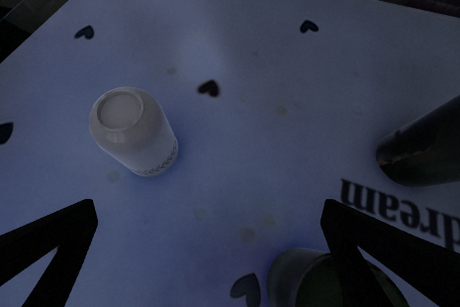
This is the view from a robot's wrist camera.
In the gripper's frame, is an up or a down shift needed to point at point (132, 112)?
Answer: up
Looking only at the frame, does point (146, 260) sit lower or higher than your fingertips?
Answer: Lower
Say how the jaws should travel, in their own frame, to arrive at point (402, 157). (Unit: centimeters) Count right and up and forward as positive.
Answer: [19.1, -3.8, 11.5]
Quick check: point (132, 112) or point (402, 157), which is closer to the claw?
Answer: point (132, 112)
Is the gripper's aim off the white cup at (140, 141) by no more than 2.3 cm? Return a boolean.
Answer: False
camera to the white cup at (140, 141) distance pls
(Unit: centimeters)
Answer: 16.7
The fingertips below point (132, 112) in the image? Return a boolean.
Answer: True
